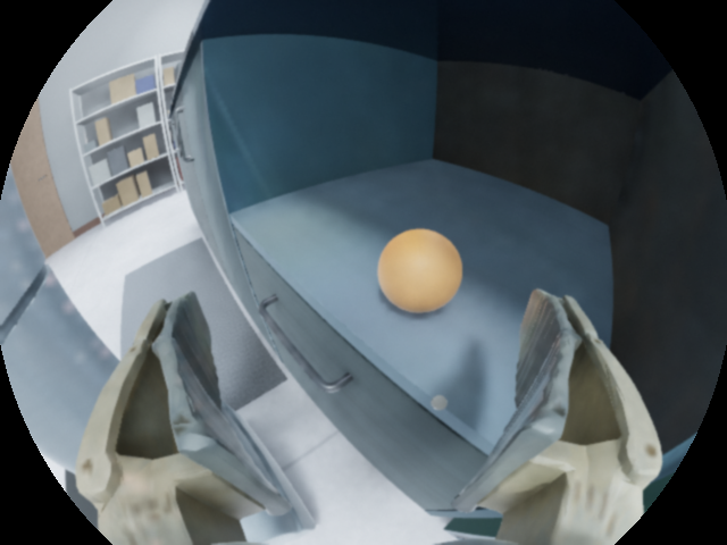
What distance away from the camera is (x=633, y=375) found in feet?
0.30

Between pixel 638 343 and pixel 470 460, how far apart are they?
0.16m

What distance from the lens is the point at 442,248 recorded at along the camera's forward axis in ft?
0.57

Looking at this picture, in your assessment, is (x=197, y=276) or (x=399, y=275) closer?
(x=399, y=275)

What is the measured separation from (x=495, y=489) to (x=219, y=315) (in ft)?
3.57

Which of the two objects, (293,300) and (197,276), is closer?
(293,300)

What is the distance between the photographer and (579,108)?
321 mm

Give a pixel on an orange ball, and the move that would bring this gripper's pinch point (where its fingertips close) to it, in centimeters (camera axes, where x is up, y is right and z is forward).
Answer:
(433, 276), offset (1.0, 4.8, 6.0)

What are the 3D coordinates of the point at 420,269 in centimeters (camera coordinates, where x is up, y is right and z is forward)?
(0.2, 3.8, 16.7)

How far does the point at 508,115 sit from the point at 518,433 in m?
0.67

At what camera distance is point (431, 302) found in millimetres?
176

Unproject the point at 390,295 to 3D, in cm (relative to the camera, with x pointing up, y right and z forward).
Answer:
(-1.7, 2.0, 18.7)

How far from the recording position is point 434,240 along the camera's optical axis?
176 millimetres

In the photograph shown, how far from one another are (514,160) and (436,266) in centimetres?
54.0

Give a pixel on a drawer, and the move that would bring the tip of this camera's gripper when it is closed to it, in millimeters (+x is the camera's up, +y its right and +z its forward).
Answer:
(308, 345), offset (-84, -71, 214)

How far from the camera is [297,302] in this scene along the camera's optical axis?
0.890 ft

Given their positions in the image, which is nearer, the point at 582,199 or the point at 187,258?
the point at 582,199

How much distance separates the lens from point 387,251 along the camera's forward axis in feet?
0.61

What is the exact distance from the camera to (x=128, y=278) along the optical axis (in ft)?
3.66
